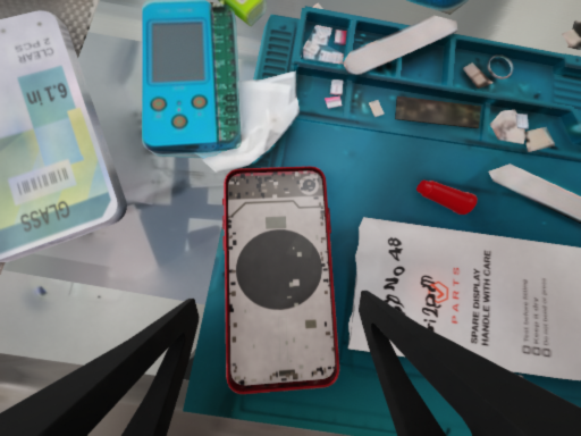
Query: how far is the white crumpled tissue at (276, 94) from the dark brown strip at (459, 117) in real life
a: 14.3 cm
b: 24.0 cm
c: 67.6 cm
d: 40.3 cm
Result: a
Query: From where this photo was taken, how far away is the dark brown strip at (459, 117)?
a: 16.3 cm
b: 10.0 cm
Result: a
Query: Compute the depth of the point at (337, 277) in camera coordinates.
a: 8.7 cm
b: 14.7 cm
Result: b
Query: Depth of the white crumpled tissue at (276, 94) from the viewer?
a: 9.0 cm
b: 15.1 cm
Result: b
